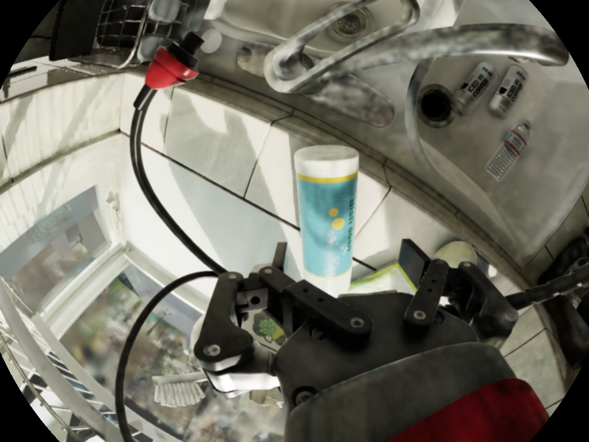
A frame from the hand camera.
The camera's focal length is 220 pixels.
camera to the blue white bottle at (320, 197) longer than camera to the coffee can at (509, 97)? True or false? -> False
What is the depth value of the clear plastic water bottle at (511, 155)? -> From the lens, the clear plastic water bottle at (511, 155) is about 35.1 centimetres away.
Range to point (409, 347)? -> The estimated depth of point (409, 347) from the camera is 6.4 centimetres.
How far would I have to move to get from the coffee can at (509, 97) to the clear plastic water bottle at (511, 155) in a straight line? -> A straight line from the coffee can at (509, 97) to the clear plastic water bottle at (511, 155) would be 14.6 centimetres long.
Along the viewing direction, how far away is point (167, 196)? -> The distance between the lens and point (167, 196) is 33.5 centimetres.
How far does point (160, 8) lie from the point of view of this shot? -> The depth of point (160, 8) is 14.6 centimetres.
